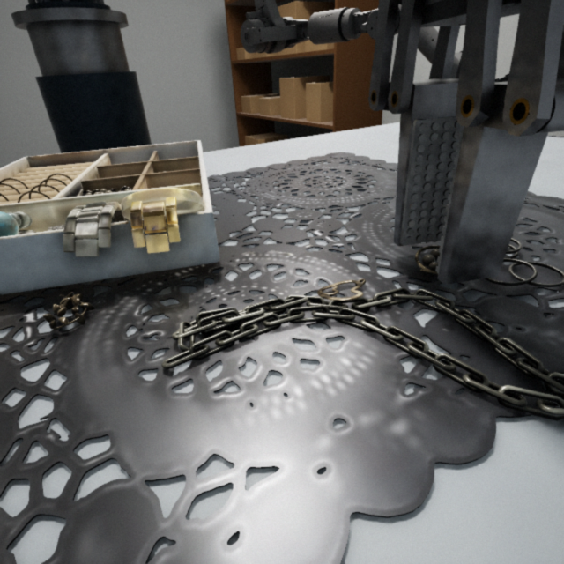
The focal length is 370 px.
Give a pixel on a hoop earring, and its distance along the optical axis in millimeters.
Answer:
(427, 262), 163 millimeters

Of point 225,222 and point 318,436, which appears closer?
point 318,436

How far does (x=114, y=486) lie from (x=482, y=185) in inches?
5.31

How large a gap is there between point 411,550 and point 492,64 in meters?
0.119

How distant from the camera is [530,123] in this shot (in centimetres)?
8.8

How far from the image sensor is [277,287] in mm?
158

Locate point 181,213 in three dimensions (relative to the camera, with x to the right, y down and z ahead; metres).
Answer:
(-0.045, -0.031, 0.166)

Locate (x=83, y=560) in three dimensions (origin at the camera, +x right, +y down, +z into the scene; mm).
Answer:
(-39, 54, 72)

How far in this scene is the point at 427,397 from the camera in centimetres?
10.2

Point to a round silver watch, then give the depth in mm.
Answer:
(88, 220), 152 mm

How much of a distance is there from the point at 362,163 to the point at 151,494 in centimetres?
33.1

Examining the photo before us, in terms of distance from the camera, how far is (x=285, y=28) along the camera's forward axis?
80.1 cm

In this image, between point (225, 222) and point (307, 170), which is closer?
point (225, 222)

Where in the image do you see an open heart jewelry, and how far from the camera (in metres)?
(359, 294), 0.140 metres

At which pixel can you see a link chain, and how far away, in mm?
[256,316], 135 mm

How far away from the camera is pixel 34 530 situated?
0.258 ft

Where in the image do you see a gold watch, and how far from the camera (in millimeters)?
(141, 206), 148 millimeters

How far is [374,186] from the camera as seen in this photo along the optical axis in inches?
11.11

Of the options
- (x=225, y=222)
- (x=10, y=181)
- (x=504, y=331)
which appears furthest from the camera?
(x=10, y=181)

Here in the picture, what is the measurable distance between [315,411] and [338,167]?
0.281 meters

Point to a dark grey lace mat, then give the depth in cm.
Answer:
(275,434), 9.5 cm

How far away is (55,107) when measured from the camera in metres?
0.576

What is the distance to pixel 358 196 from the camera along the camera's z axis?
0.858ft
